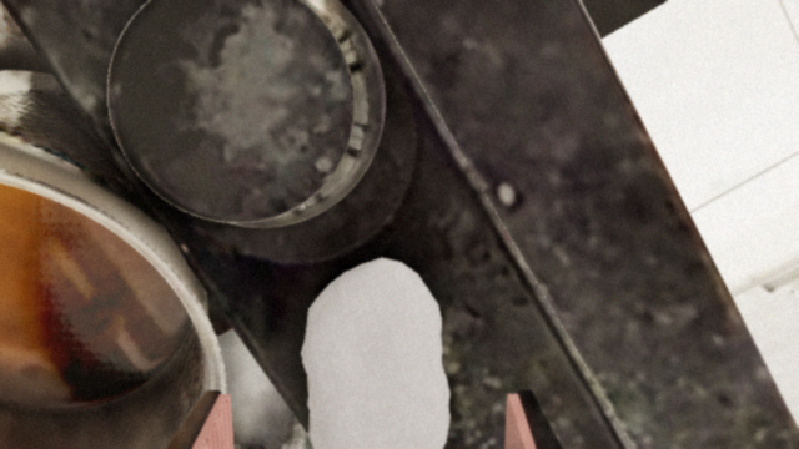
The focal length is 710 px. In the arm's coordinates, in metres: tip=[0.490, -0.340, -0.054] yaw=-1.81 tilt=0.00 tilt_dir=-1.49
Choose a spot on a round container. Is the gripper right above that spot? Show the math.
Round container: pixel (230, 126)
Where the gripper would land: (371, 387)
Error right in the picture ≈ -0.040 m
Error up in the picture ≈ 0.082 m
Picture right, in the arm's axes = (cos(yaw), sin(yaw)) = (cos(-1.81), sin(-1.81)) = (-0.237, -0.972)
Picture up, in the arm's axes = (-sin(yaw), cos(yaw)) = (0.972, -0.237)
Move = error right × picture right + error up × picture up = -0.040 × (-0.237, -0.972) + 0.082 × (0.972, -0.237) = (0.089, 0.019) m
New position = tip + move = (0.490, -0.340) + (0.089, 0.019) = (0.579, -0.321) m
Distance to move = √(0.089² + 0.019²) = 0.091 m
Lined up (within 0.02 m)? 0.091 ≥ 0.02, so no
